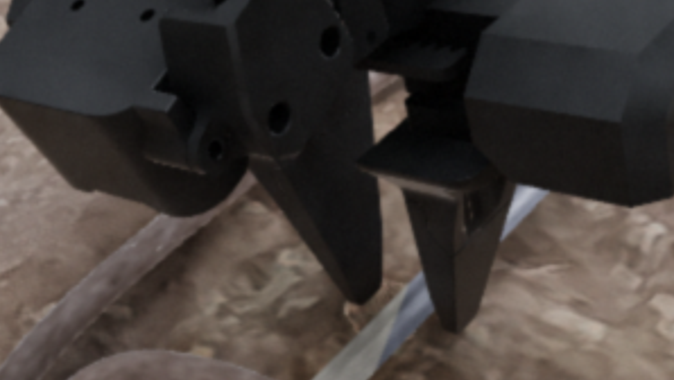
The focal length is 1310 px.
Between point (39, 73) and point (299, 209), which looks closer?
point (39, 73)

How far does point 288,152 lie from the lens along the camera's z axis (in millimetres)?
233

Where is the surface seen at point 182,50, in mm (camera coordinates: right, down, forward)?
(-27, -24, 226)

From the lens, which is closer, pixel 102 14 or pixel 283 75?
pixel 283 75

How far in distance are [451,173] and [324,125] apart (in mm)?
72

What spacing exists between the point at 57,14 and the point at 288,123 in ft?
0.189

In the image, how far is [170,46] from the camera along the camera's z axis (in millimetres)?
227

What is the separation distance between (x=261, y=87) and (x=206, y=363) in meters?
0.126

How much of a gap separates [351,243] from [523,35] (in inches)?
4.48

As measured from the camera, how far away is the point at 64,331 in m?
0.352

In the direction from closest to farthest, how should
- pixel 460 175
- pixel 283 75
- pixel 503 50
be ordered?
1. pixel 283 75
2. pixel 503 50
3. pixel 460 175

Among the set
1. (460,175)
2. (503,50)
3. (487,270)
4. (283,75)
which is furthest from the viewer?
(487,270)

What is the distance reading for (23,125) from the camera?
0.837ft

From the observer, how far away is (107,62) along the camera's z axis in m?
0.240

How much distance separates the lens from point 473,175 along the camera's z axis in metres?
0.269

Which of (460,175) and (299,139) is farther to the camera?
(460,175)

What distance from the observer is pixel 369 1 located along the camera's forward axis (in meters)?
0.265

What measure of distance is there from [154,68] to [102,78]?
0.011m

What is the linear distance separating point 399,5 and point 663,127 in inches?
2.72

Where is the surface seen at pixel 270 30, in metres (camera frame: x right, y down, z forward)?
(-0.011, -0.027, 0.223)

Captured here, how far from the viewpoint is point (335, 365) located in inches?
13.16

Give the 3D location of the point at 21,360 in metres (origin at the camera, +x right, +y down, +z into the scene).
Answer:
(-0.082, 0.044, 0.341)

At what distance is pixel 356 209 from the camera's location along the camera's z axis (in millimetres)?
348
